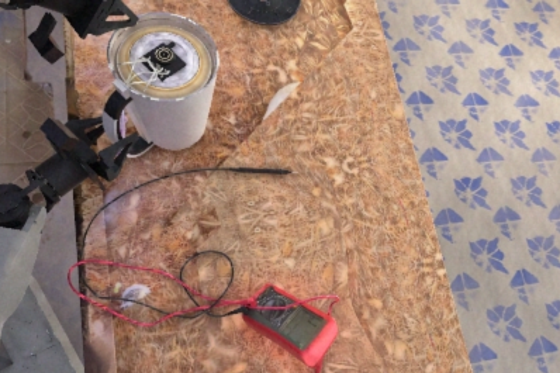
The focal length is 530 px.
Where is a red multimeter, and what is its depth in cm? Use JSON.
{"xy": [314, 338], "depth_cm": 84.2}
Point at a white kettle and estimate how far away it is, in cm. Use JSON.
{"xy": [182, 75], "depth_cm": 83.0}
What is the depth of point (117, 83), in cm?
79.5
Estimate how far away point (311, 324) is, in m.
0.860
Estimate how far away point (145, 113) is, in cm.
85.1
